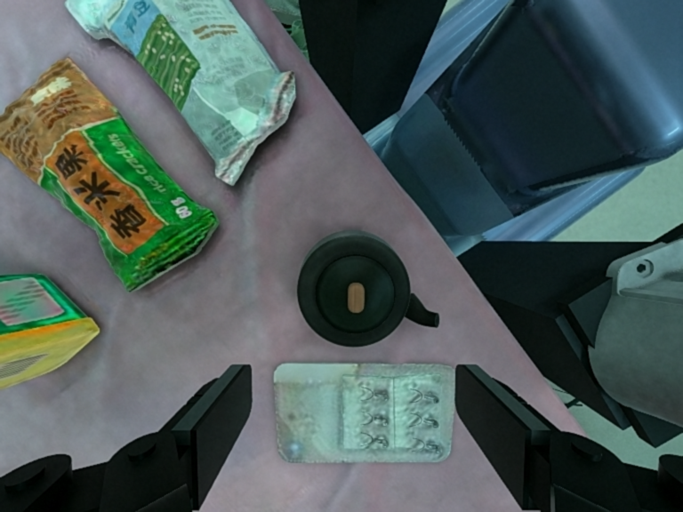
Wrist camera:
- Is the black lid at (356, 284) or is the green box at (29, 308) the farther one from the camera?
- the green box
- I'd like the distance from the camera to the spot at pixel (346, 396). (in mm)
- about 233 millimeters
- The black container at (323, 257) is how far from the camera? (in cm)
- about 17.7 centimeters
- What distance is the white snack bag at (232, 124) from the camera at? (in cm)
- about 20.0 centimeters
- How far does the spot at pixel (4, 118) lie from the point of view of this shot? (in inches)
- about 8.3 inches
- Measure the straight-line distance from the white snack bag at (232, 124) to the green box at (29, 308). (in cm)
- about 23.1 centimeters
